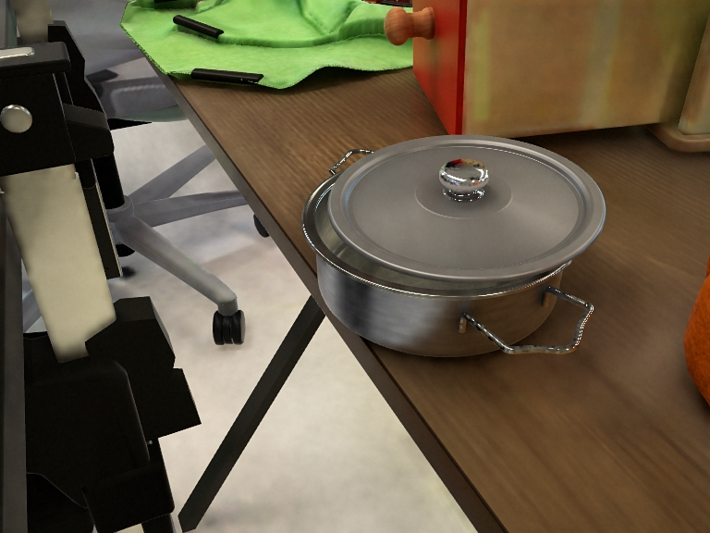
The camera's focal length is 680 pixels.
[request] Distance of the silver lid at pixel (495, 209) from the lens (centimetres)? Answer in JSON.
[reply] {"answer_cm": 23.6}
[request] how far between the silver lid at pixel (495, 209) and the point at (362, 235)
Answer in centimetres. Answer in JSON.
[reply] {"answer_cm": 4.7}
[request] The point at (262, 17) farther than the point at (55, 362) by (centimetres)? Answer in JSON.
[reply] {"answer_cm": 33.0}
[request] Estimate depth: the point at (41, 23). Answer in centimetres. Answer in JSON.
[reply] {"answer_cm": 39.0}
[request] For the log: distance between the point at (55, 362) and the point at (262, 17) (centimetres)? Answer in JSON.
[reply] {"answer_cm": 39.9}
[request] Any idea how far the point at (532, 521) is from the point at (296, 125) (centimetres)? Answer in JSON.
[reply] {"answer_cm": 26.8}
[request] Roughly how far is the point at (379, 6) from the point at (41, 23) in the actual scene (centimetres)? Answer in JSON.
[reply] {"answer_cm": 22.7}
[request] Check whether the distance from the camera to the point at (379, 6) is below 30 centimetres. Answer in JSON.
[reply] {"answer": false}
